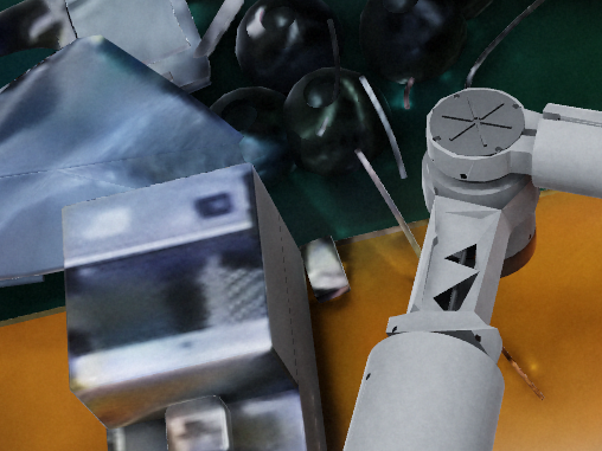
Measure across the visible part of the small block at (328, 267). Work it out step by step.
Real size ~ 2.3 cm
Opposite edges: (308, 274), (341, 263)
Apparent size = sqrt((341 - 308)**2 + (274 - 263)**2) = 35 px
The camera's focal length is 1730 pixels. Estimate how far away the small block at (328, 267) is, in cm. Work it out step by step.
Depth = focal length * real size / apparent size = 1730 * 2.3 / 35 = 113.7 cm
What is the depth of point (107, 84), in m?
1.089
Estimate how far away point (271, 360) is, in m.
1.020
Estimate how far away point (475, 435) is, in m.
0.830
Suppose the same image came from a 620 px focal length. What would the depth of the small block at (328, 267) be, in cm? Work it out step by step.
Depth = focal length * real size / apparent size = 620 * 2.3 / 35 = 40.7 cm
